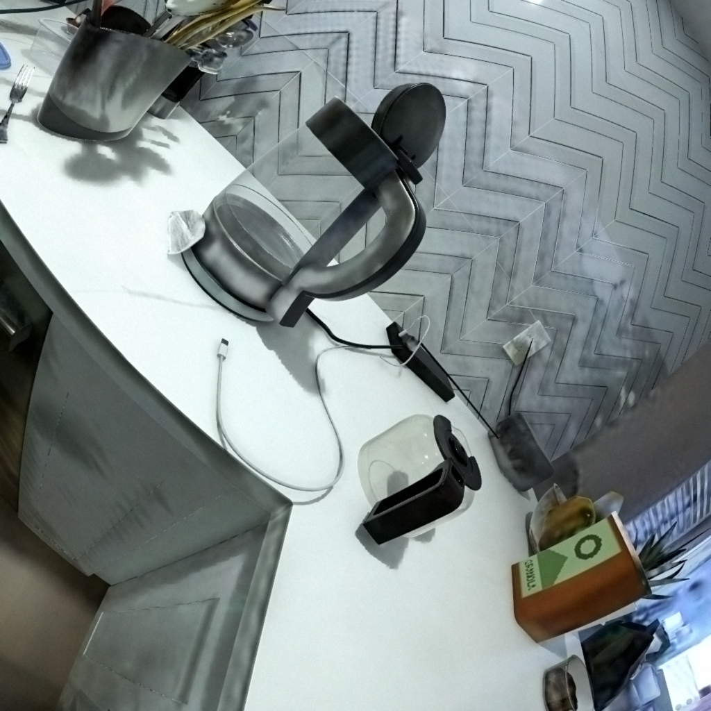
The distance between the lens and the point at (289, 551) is 22.8 centimetres.
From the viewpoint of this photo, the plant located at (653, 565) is 51.0 centimetres away.
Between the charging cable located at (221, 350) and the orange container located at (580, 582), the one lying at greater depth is the orange container.
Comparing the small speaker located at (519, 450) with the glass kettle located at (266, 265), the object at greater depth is the small speaker.
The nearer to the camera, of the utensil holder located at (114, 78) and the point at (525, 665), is the utensil holder located at (114, 78).
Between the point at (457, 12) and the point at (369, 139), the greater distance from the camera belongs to the point at (457, 12).
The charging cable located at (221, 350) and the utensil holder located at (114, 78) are 34.9 centimetres apart.
